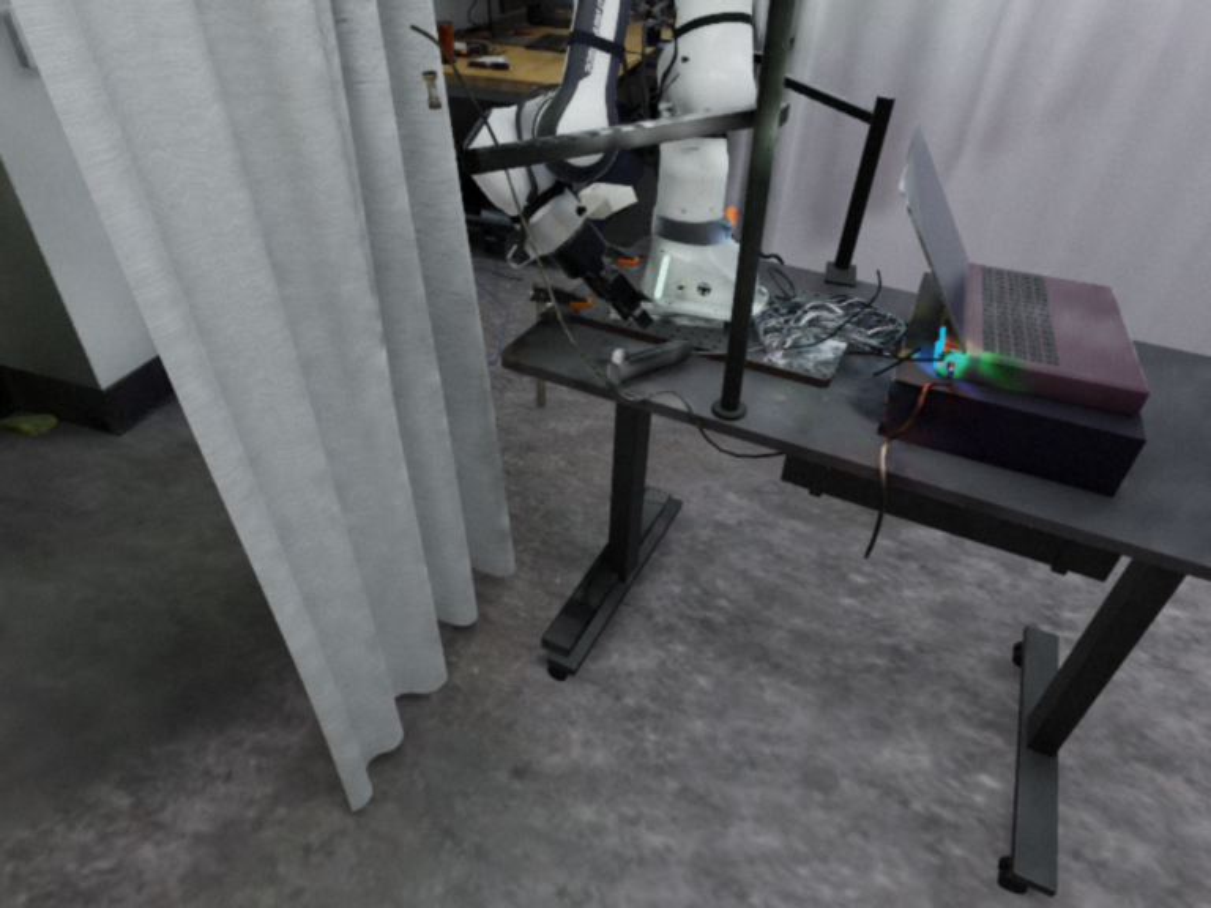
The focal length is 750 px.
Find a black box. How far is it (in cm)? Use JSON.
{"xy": [1049, 437], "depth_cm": 95.5}
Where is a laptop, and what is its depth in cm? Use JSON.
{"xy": [1035, 339], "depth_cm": 101.4}
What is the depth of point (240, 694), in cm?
157.4
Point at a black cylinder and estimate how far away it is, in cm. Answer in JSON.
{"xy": [658, 355], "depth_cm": 114.3}
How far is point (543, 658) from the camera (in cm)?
169.2
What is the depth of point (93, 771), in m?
1.424
